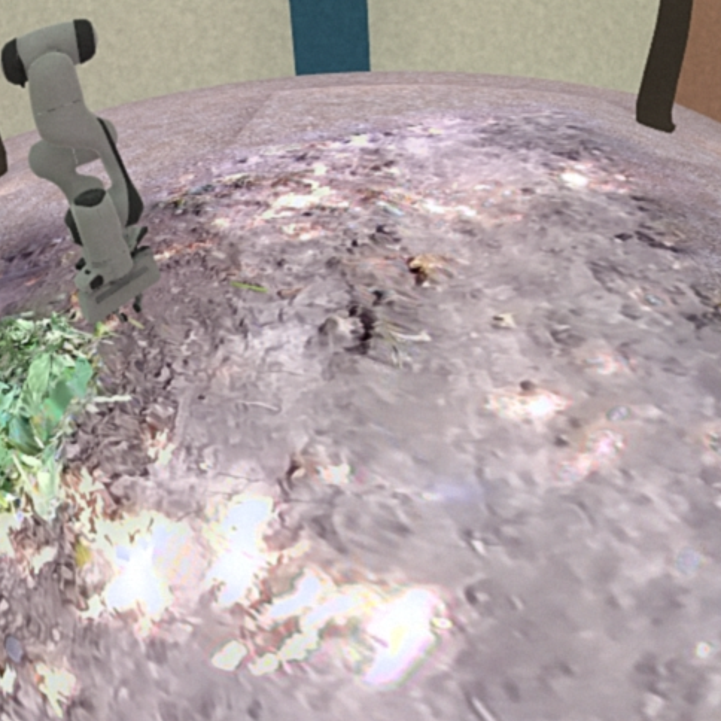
What is the depth value of pixel (17, 443), in mm?
=> Close to 575 millimetres.
Judge whether pixel (91, 221) lies more than 870 millimetres away from the camera.
=> No.
Pixel (27, 426) — depth, in mm?
=> Approximately 614 millimetres.
Estimate the distance between the camera and pixel (87, 151). Answer in mm.
=> Pixel (87, 151) sits about 806 millimetres away.
Please tell me whether pixel (69, 84) or pixel (73, 225) is farther from the camera.
=> Pixel (73, 225) is the more distant one.
Find the real distance, not the image one, between pixel (87, 151) and pixel (27, 426). Answer in mm.
=> About 685 millimetres.
